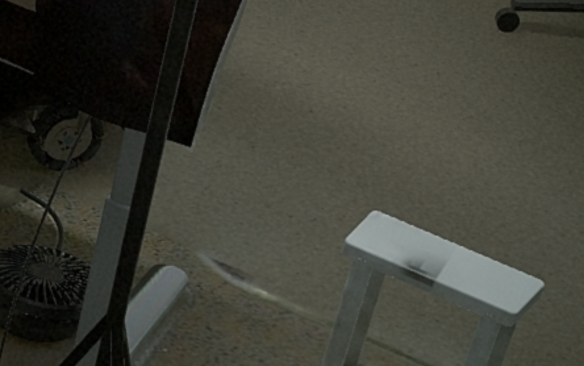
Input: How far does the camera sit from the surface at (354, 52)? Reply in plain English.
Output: The depth is 4.52 m.
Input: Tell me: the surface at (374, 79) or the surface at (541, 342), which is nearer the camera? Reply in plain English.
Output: That would be the surface at (541, 342).
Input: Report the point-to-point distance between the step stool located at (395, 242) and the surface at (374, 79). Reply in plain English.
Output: It's about 1.14 m.
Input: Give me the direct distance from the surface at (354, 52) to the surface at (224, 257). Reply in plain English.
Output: Estimated: 0.93 m.
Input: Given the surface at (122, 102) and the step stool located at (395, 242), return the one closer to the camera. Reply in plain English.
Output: Pretty sure it's the surface at (122, 102).
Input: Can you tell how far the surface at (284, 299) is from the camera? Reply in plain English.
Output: The surface at (284, 299) sits about 3.67 m away.
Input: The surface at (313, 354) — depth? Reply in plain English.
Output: It's about 3.55 m away.
